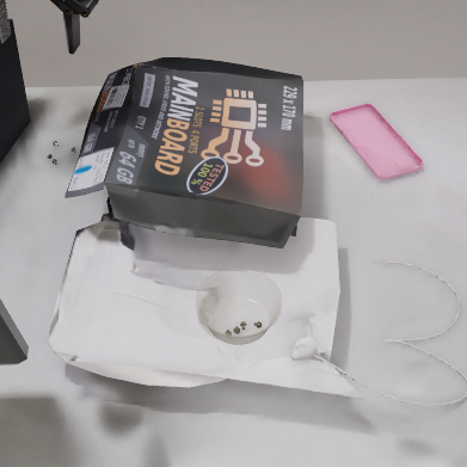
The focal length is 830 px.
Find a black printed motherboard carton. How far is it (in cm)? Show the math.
Pixel: (198, 146)
Edges: (85, 131), (303, 163)
Apparent size = sqrt((303 - 85)^2 + (163 - 131)^2) = 220 px
Physical size ≈ 28.8 cm
Distance from the camera = focal length * physical size / apparent size = 830 * 28.8 / 220 = 108.7 cm
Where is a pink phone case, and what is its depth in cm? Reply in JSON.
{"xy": [366, 124], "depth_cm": 129.0}
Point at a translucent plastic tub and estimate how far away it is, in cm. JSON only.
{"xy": [256, 290], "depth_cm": 95.2}
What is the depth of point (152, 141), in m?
1.062
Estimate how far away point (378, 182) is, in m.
1.189
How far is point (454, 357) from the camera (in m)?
0.955
